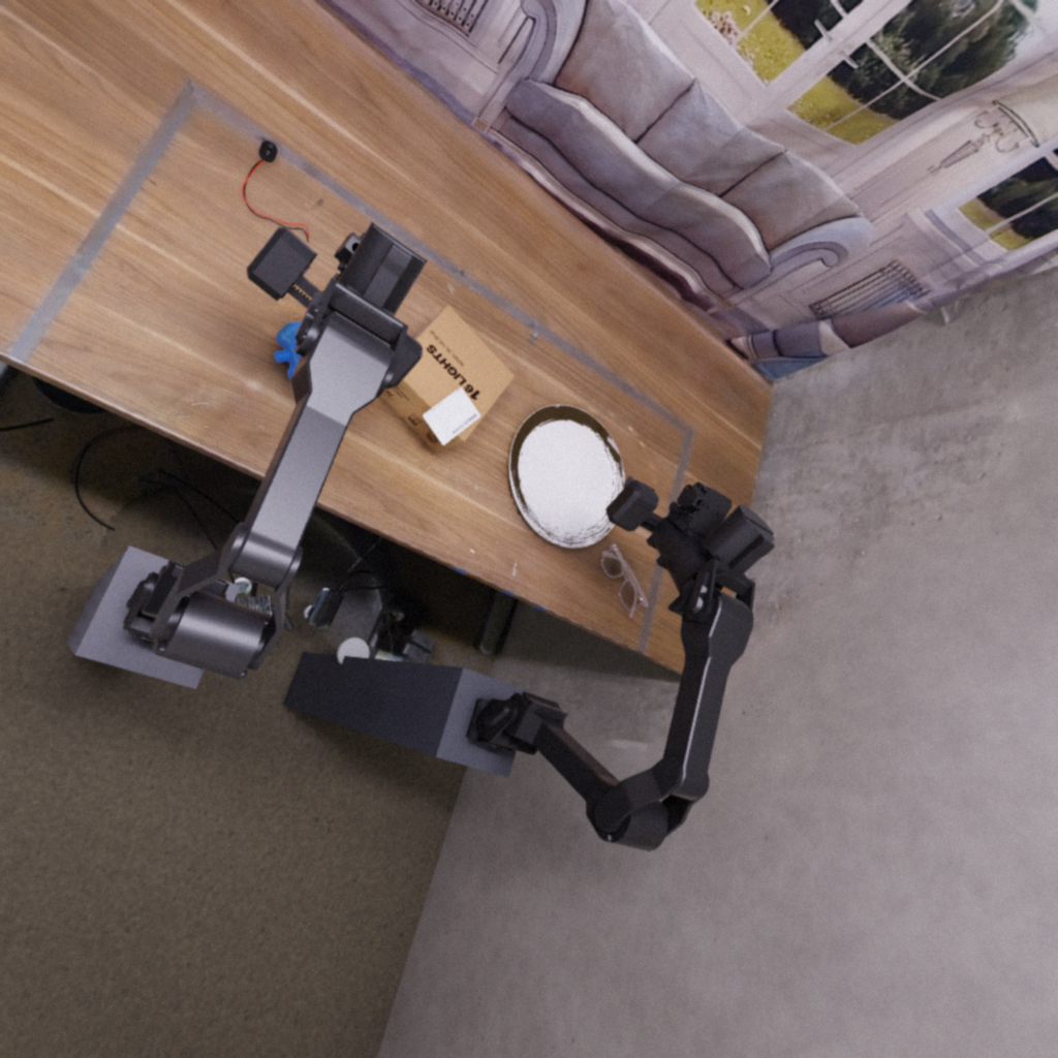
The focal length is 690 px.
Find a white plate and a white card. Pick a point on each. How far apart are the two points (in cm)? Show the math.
White plate: pixel (577, 459), depth: about 126.4 cm
White card: pixel (452, 408), depth: about 102.6 cm
Offset in the image plane: about 21.0 cm
Depth offset = 126.4 - 102.6 = 23.8 cm
Straight-line distance = sqrt(offset in the image plane^2 + depth offset^2) = sqrt(21.0^2 + 23.8^2) = 31.7 cm
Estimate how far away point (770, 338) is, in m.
1.48
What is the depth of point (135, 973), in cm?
151.2
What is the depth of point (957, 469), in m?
1.20
